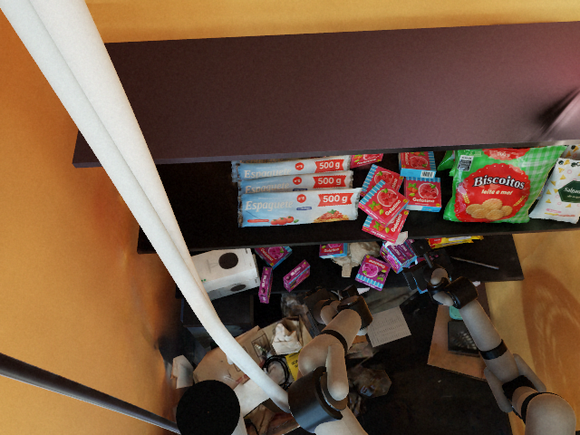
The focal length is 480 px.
Checking: how far is the purple box at (x=300, y=269) from my camera right now?
=> roughly 58.4 inches
I want to know how far the pink box at (x=377, y=229) is from the camera.
=> roughly 46.7 inches
How far is the pink box at (x=377, y=229) to the purple box at (x=300, y=269)?
=> roughly 14.6 inches
Is the spot at pixel (x=541, y=111) more remote from the camera than the spot at pixel (x=518, y=159)? Return a boolean.
=> false
Using depth, how far is the spot at pixel (x=295, y=275) from the spot at pixel (x=518, y=380)?
=> roughly 25.6 inches
What's the length of the vector from the spot at pixel (x=541, y=111) to the spot at pixel (x=220, y=66)?
=> roughly 24.1 inches
